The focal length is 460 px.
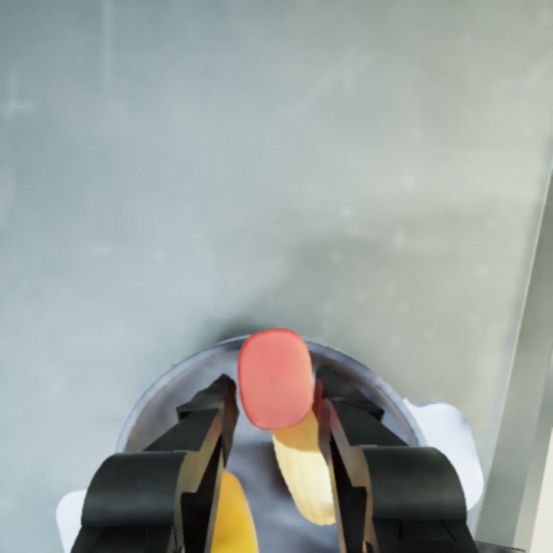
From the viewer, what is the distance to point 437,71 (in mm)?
216

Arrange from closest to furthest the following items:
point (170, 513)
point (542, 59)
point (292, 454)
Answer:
point (170, 513), point (292, 454), point (542, 59)

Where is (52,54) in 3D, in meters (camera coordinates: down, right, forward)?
(-0.109, -0.110, 0.225)

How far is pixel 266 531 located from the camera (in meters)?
0.213

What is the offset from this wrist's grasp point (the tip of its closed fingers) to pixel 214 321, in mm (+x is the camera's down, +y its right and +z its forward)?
(-20, -30, 46)

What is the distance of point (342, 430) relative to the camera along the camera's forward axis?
0.409 ft

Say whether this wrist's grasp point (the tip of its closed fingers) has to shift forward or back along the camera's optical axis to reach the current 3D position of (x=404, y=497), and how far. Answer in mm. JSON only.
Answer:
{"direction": "back", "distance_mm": 80}

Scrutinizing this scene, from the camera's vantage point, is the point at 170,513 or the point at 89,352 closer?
the point at 170,513

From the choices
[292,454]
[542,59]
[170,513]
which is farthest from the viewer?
[542,59]

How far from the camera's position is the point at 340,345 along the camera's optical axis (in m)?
0.218

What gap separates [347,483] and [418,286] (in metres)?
0.108

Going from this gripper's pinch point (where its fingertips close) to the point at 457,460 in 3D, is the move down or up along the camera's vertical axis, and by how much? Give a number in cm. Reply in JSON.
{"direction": "down", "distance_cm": 2.4}

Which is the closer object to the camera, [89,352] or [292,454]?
[292,454]

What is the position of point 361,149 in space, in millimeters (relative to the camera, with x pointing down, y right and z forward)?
(-60, 40, 218)

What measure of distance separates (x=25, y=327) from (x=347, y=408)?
0.170m

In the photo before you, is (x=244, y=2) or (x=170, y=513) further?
(x=244, y=2)

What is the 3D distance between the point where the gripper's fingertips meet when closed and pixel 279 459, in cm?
3.7

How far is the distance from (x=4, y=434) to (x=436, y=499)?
215mm

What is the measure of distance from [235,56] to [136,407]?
0.166m

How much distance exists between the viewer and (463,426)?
163 mm

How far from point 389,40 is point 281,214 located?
0.097 m

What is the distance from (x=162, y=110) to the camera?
22.2 centimetres

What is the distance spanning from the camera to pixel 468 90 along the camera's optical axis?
21.5 centimetres

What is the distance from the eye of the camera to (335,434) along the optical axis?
0.136 meters

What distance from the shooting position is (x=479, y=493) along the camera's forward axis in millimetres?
163

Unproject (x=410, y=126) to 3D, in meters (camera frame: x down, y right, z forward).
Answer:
(-0.071, 0.064, 0.217)

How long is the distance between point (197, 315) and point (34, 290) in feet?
0.269
